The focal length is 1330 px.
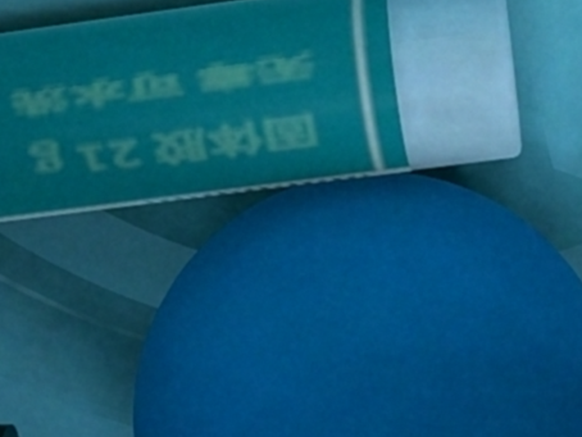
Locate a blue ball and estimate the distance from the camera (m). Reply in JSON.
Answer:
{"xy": [394, 324], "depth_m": 0.143}

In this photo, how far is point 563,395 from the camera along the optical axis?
5.81 inches

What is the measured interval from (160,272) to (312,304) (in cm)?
5.7

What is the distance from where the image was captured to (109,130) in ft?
0.518

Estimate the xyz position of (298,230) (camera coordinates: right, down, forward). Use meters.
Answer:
(0.001, 0.001, 0.154)

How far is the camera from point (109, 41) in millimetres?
160

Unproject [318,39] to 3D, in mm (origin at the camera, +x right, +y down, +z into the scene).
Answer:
(3, -21, 154)

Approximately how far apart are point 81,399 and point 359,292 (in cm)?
7.0

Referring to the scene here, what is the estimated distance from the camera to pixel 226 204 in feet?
0.625

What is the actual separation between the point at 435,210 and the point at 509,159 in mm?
32

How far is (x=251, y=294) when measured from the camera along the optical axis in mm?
150

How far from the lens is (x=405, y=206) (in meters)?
0.155

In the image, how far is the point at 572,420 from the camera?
148 mm

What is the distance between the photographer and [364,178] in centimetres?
16.3
